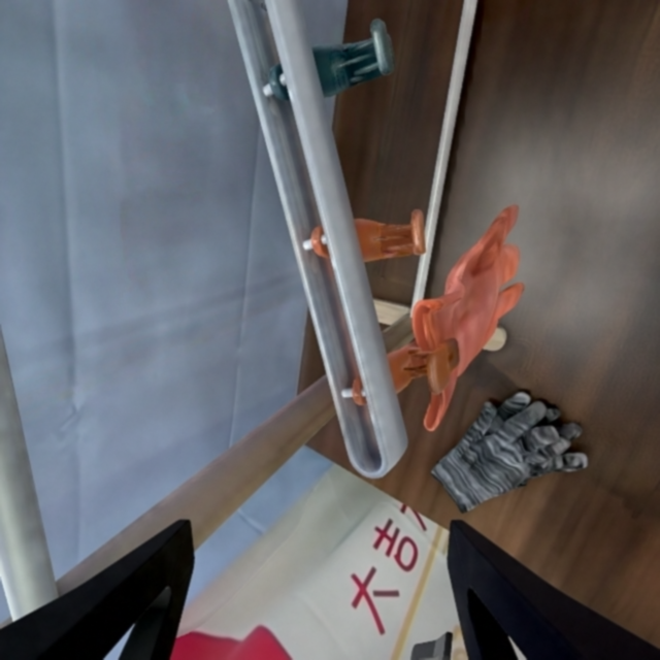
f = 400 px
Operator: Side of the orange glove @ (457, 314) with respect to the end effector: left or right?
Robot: right
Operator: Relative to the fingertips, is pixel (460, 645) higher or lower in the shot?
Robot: lower
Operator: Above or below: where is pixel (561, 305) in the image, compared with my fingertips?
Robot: above
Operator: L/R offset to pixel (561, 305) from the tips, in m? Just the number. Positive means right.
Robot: +0.250
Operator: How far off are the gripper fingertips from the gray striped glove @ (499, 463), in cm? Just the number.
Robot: 43.6
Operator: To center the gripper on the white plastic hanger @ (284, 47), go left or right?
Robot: left
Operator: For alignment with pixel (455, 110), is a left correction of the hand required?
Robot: no
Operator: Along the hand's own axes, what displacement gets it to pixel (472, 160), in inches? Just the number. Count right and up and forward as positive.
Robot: +6.3, +5.7, +15.3
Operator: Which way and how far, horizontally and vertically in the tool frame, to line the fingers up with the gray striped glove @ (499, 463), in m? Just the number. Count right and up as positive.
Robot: +0.203, -0.198
